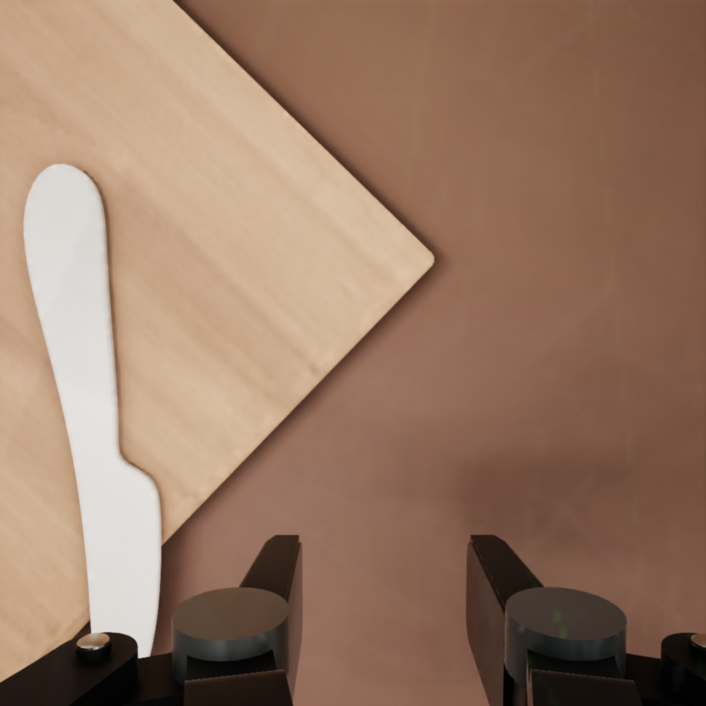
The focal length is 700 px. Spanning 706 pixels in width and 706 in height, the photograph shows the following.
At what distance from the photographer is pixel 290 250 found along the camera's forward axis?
22.8cm

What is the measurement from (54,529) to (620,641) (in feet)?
0.62

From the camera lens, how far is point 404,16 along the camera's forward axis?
24.1 centimetres

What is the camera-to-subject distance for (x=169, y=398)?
0.753 ft

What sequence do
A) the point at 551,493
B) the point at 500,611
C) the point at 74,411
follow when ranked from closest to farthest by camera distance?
the point at 500,611, the point at 74,411, the point at 551,493

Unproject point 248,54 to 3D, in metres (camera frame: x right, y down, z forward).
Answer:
(-0.036, -0.103, 0.241)

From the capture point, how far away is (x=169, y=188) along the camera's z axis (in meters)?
0.23

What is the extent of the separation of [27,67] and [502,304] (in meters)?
0.18

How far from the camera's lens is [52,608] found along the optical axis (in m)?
0.23

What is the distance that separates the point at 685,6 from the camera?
0.24 metres

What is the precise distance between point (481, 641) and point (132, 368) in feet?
0.48

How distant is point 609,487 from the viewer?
24.7 cm

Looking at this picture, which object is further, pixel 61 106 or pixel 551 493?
pixel 551 493

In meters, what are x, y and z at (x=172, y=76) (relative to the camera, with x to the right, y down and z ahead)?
(-0.058, -0.090, 0.226)

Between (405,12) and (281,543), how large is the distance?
187mm

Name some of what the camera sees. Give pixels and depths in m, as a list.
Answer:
- white knife [67,214]: 0.224 m

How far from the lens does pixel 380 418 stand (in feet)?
0.81

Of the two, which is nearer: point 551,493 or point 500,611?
point 500,611
